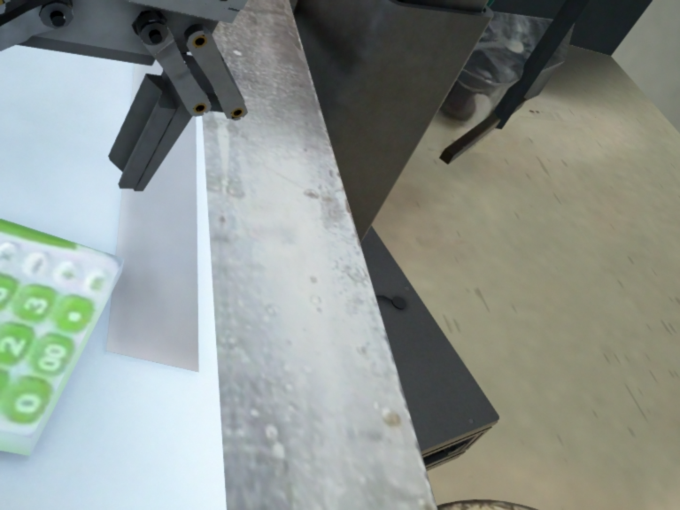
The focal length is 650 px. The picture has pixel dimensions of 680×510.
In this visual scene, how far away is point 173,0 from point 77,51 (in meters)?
0.042

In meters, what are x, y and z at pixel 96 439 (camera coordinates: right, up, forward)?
(-0.108, -0.082, 0.289)

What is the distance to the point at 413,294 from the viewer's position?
1204 mm

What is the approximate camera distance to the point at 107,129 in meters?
0.427

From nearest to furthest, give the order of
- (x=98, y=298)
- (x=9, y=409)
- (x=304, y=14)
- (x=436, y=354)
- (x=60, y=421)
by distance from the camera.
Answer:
(x=9, y=409) → (x=60, y=421) → (x=98, y=298) → (x=304, y=14) → (x=436, y=354)

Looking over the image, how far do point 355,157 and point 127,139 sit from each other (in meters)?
0.411

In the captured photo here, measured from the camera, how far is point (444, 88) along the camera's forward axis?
2.250ft

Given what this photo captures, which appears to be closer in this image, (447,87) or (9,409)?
(9,409)

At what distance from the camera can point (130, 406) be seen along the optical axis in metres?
0.306

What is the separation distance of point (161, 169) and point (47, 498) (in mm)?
215

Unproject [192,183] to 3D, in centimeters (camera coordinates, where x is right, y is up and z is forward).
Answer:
(-9.4, 4.6, 41.9)

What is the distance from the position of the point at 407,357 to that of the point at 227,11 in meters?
0.904

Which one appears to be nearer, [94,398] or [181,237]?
[94,398]

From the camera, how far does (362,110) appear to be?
2.133 feet

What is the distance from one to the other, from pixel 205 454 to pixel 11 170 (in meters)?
0.201

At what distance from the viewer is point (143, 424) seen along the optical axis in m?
0.302

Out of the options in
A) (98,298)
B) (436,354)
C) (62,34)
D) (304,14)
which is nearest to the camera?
(62,34)

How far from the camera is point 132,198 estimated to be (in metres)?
0.390

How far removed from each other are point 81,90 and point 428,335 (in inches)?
32.19

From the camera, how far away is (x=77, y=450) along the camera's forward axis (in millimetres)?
283

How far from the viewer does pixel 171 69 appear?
26.0cm

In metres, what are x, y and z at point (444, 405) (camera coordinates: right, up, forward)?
(0.169, -0.242, 1.055)
